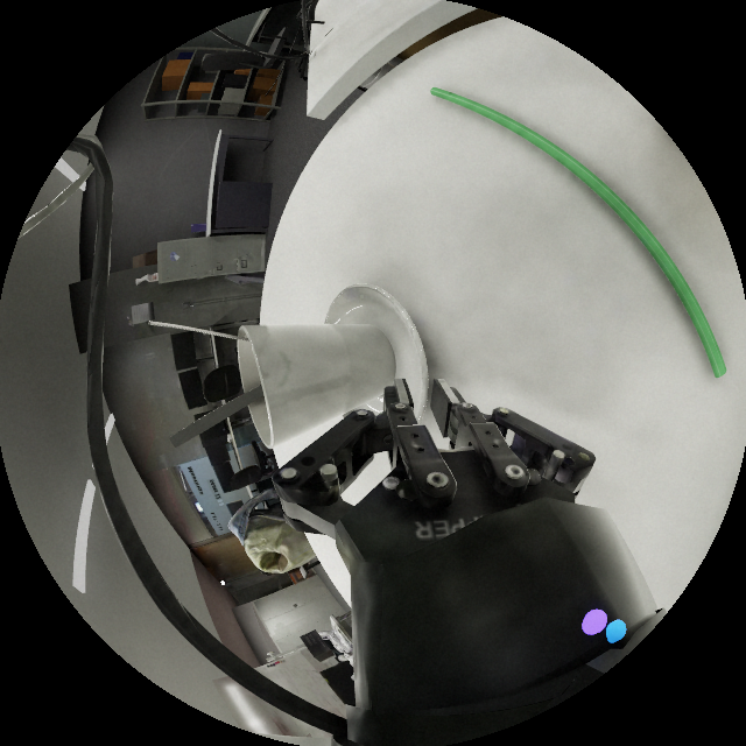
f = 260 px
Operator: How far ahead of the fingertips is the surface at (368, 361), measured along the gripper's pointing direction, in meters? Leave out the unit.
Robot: 0.023
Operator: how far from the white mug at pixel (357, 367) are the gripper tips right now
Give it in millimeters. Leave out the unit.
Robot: 44
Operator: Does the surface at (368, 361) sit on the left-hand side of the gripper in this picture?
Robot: Yes
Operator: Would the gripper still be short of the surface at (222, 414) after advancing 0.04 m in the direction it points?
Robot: No
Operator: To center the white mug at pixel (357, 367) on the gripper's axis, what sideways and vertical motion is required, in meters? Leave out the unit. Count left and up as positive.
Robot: +0.040, +0.013
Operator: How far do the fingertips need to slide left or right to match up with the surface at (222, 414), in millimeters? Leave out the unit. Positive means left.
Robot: +156
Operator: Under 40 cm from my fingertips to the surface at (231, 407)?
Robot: Yes
